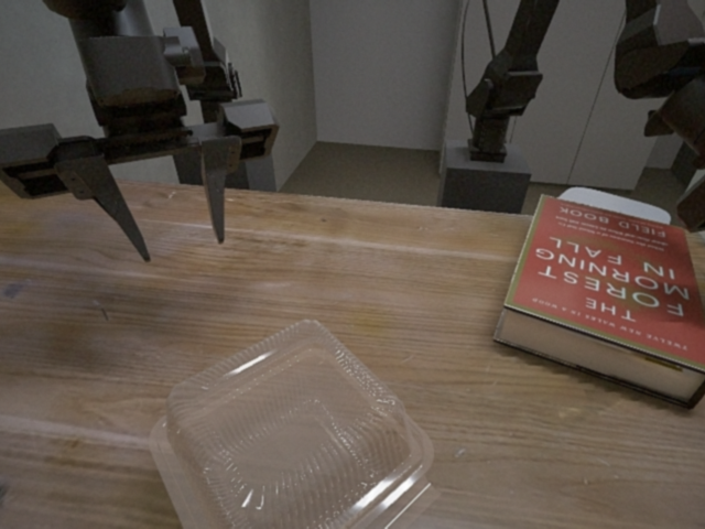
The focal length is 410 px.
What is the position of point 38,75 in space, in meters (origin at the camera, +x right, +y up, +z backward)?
(-0.716, 0.430, -0.960)

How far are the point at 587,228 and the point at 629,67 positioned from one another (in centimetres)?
16.5

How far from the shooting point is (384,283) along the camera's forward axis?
439mm

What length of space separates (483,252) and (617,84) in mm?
225

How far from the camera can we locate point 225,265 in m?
0.465

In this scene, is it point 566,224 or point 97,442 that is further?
point 566,224

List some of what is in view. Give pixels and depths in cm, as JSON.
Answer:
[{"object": "clear clamshell container", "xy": [209, 452], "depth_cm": 19.9}, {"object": "red book", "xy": [624, 308], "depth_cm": 34.4}]

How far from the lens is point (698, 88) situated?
1.187 ft

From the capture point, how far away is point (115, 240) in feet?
1.655

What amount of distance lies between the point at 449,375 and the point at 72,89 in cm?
118.1

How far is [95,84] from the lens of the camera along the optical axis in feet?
0.794

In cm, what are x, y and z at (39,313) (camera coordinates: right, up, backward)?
(-29.9, -4.7, -40.2)

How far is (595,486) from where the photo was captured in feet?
0.878

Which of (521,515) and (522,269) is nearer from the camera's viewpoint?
(521,515)

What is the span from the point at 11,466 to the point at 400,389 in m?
0.273

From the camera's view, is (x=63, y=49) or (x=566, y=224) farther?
(x=63, y=49)

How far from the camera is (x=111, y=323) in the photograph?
1.283 ft

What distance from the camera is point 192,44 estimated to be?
266 mm
